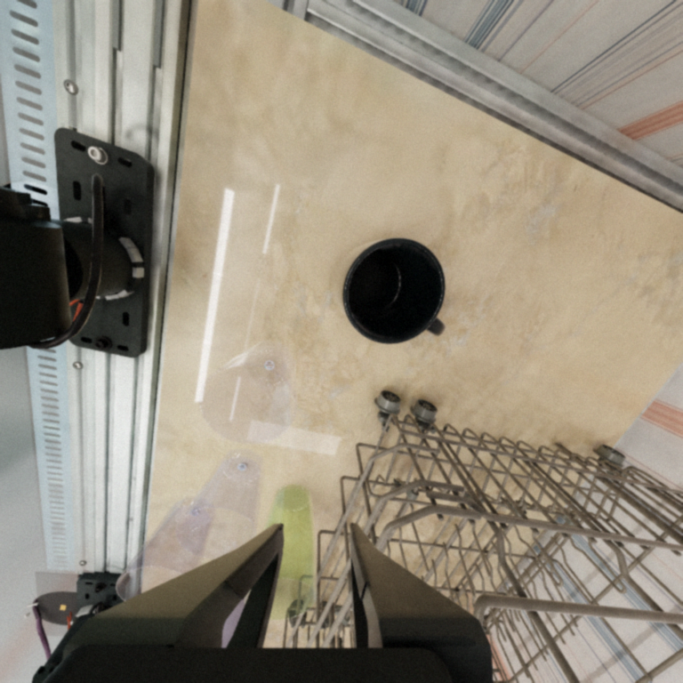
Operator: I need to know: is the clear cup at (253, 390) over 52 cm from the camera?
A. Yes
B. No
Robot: B
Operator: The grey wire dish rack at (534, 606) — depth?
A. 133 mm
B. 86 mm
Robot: A
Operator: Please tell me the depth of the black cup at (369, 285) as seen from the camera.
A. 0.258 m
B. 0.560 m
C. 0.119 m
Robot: A
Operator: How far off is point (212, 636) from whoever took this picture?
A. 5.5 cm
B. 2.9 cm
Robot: A
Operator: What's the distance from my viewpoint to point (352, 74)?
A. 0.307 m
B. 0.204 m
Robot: B
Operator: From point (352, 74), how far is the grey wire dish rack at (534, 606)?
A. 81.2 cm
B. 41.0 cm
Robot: B
